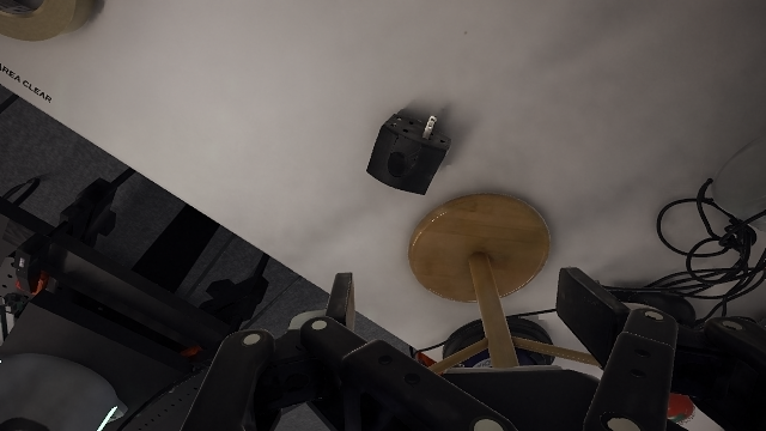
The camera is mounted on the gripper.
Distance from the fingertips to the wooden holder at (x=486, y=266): 266 mm.
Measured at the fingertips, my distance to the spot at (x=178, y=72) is 319 mm.
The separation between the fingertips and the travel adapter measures 177 mm.
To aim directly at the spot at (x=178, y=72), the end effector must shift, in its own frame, up.
